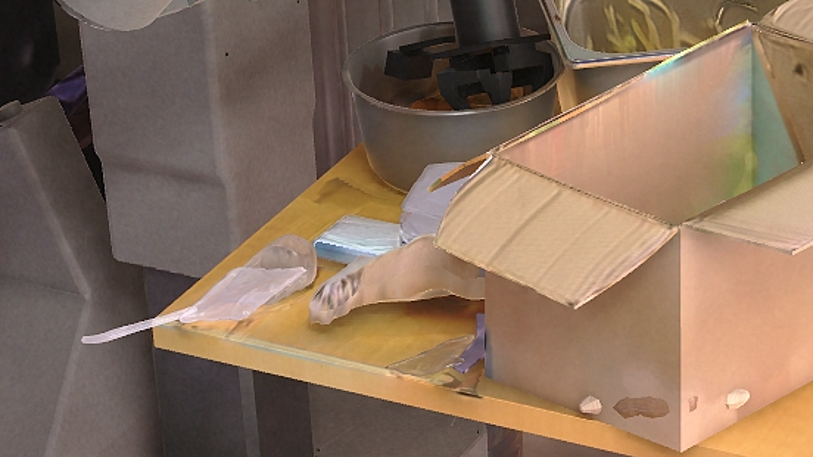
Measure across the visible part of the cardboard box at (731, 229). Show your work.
Physical size ≈ 28.3 cm
Endpoints: (650, 69), (809, 381)
Size in the image = √((809 - 650)² + (381 - 69)²) = 350 px
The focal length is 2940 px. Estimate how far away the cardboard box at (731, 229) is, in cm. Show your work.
Distance from the camera = focal length × physical size / size in the image = 2940 × 28.3 / 350 = 237.7 cm
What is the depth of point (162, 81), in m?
2.837
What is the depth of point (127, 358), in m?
3.117
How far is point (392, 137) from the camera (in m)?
2.591
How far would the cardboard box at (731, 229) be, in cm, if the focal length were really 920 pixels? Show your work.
Distance from the camera = focal length × physical size / size in the image = 920 × 28.3 / 350 = 74.4 cm
